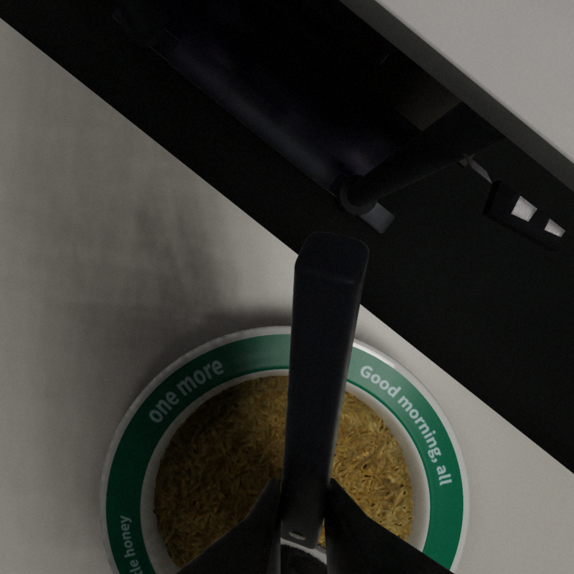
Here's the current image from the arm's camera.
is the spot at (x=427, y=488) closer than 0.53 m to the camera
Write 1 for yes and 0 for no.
1
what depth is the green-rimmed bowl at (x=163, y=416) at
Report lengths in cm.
Roughly 22.7 cm.
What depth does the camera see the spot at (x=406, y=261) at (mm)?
Roughly 1012 mm.
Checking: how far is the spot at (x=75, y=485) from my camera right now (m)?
Roughly 0.277 m.
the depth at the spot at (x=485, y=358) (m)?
Roughly 1.033 m.
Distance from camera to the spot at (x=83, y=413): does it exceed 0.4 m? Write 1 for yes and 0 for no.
0
